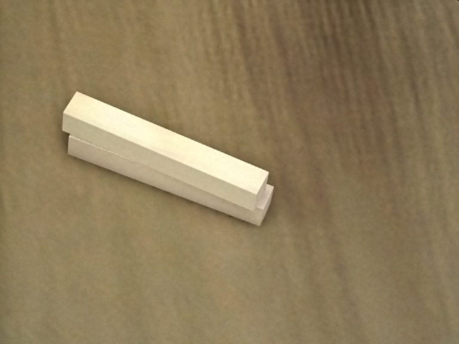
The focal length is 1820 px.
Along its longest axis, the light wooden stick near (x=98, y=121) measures 7 centimeters.
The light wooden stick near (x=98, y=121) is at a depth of 59 centimeters.
